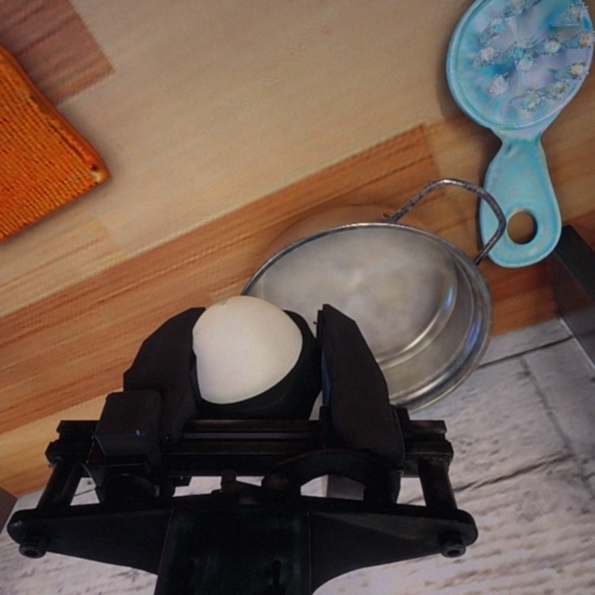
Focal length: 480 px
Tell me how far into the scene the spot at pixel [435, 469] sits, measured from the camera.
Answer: Close to 11.3 cm.
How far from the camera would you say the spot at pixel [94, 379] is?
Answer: Depth: 23.4 cm.
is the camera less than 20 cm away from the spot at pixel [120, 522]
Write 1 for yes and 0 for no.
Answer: 1
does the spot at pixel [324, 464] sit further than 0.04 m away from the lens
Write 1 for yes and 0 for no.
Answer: 1
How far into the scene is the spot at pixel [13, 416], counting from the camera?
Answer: Roughly 25.0 cm.
